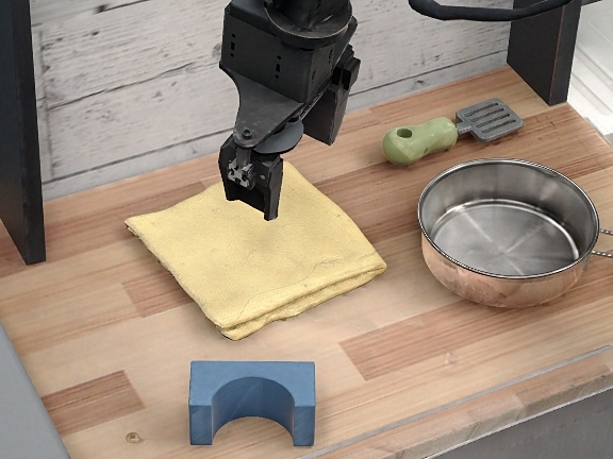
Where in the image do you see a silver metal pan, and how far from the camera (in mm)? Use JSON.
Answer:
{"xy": [501, 215], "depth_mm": 974}

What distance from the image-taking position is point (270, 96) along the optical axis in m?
0.787

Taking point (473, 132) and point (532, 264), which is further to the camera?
point (473, 132)

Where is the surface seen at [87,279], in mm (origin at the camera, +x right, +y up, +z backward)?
(-119, -27, -930)

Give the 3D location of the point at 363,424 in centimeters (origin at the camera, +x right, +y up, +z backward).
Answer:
(2.8, -9.7, -85.6)

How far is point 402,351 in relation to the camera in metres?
0.895

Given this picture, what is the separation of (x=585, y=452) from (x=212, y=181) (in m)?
0.262

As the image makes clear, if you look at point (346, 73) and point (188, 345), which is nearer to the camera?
point (346, 73)

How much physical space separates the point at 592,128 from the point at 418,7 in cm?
39.3

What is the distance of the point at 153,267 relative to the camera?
939mm

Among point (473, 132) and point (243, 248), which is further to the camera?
point (473, 132)

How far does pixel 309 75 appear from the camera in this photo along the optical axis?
2.538 feet

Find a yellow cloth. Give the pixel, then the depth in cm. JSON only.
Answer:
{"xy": [255, 255], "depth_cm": 93.2}

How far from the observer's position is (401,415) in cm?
86.1

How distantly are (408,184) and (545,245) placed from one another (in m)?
0.091

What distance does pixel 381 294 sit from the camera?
3.038ft

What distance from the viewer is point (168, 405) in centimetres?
86.3

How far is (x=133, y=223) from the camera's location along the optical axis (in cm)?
95.1

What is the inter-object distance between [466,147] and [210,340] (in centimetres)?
22.0

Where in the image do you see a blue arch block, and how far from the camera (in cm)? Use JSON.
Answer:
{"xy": [290, 395], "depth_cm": 83.1}
